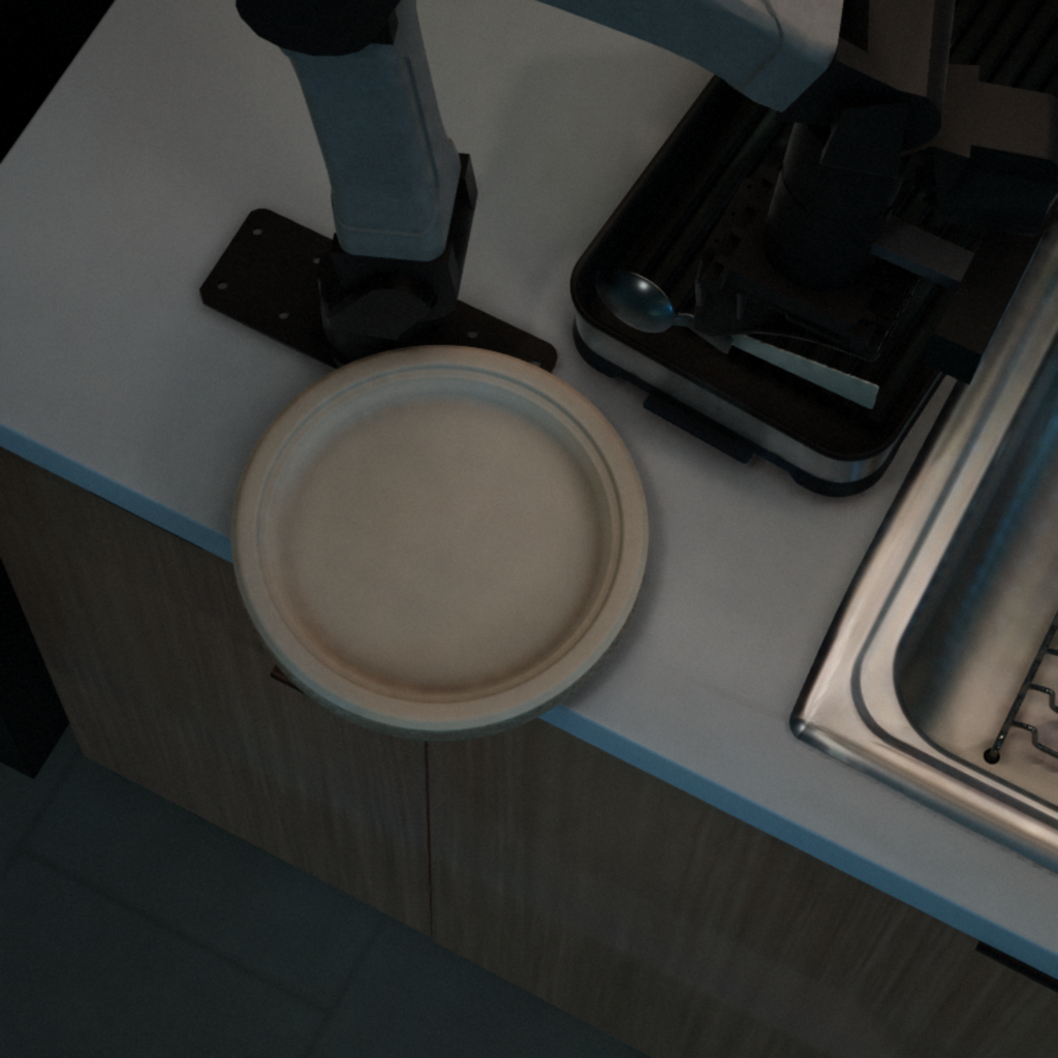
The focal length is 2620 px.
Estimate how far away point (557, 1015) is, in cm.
219.9
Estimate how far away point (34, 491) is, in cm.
160.2
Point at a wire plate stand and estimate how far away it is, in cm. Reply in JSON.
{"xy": [990, 756], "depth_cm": 152.6}
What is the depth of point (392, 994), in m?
2.203
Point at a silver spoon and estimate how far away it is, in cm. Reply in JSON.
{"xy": [653, 317], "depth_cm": 139.1}
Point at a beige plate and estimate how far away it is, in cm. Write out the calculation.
Pixel: (363, 546)
Endpoints: (230, 538), (648, 538)
Size in pixels = 648 − 230 = 418 px
Actual size ≈ 22.3 cm
Depth = focal length × actual size / size in pixels = 2620 × 22.3 / 418 = 139.8 cm
